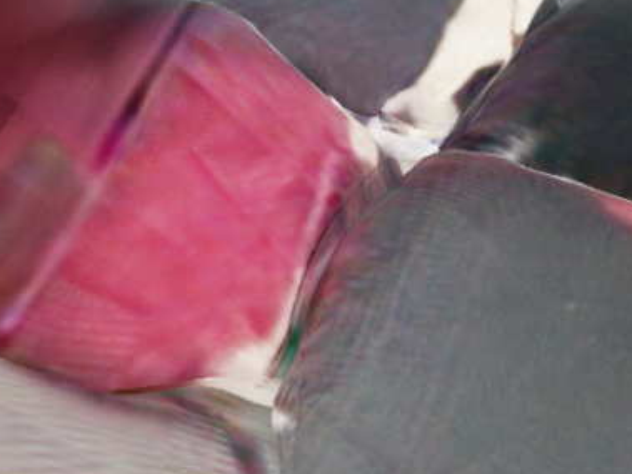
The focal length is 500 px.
Question: distance from the surface at x=312, y=421 to the surface at x=567, y=29 (meters)? A rough figure will do.
Answer: 0.19

Question: distance from the surface at x=304, y=281 to the surface at x=444, y=341 (meters)? A rough figure will do.
Answer: 0.05

Question: distance from the surface at x=549, y=456 to the surface at x=559, y=54 (meters)? A rough figure will do.
Answer: 0.16

